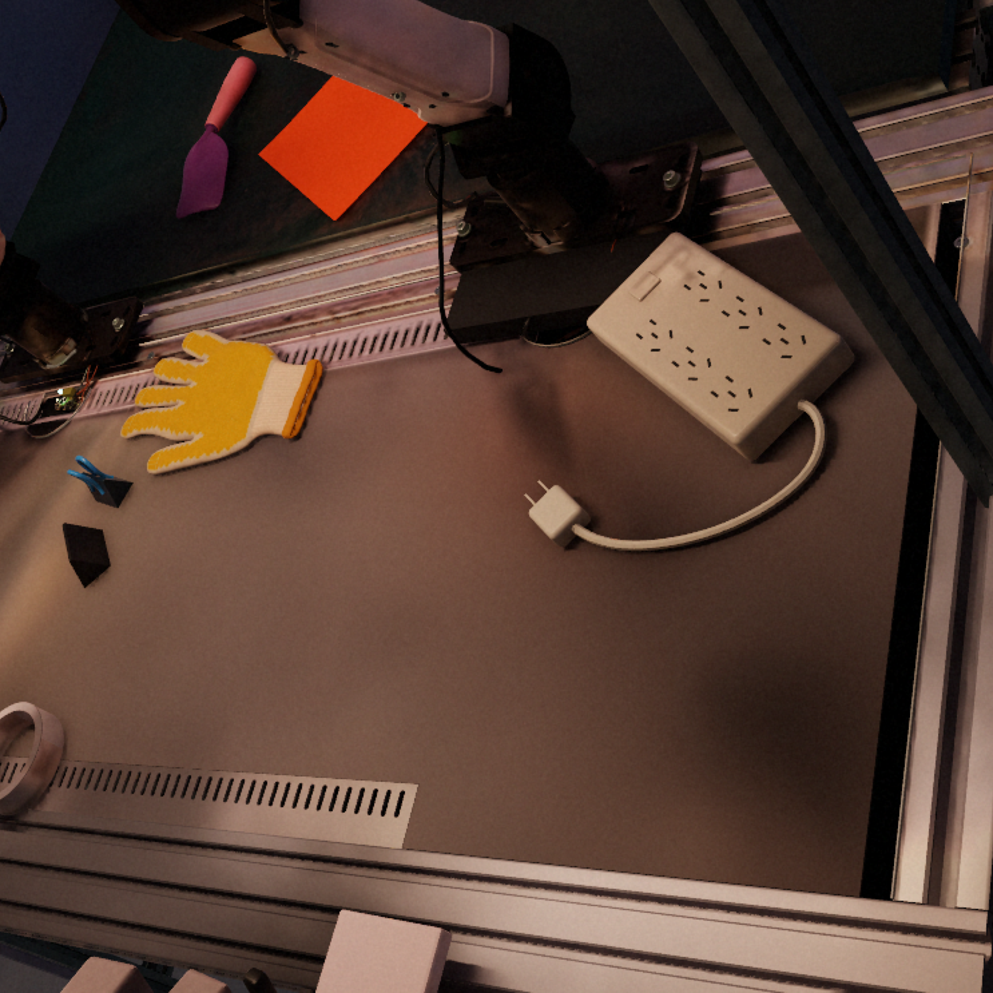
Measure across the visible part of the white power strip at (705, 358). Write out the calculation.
True size ≈ 9.0 cm
Opposite edges: (673, 399), (764, 286)
Size in pixels = √((764 - 673)² + (399 - 286)²) = 145 px
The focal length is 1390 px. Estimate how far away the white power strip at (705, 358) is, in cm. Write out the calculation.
Distance from the camera = focal length · true size / size in pixels = 1390 · 9.0 / 145 = 86.3 cm
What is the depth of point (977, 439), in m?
0.706
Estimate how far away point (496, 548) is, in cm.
93.1
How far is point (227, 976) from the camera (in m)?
0.909
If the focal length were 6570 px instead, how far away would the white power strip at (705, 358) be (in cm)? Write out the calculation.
Distance from the camera = focal length · true size / size in pixels = 6570 · 9.0 / 145 = 407.8 cm
